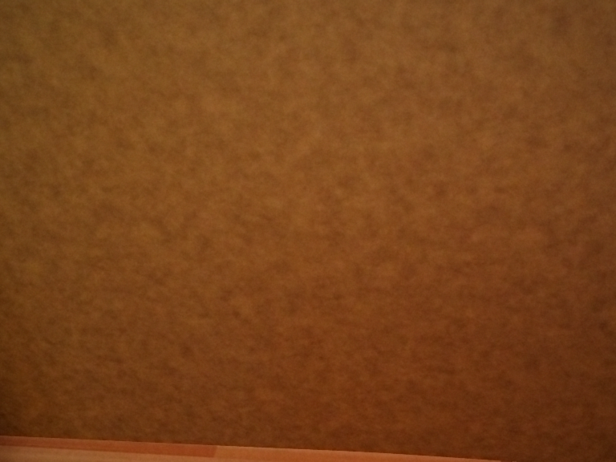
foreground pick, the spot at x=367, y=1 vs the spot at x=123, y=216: the spot at x=367, y=1
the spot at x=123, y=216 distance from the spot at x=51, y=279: 0.045m
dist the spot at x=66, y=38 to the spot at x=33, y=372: 0.152m
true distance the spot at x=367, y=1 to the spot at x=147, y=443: 0.217m
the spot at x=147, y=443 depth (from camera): 0.363m
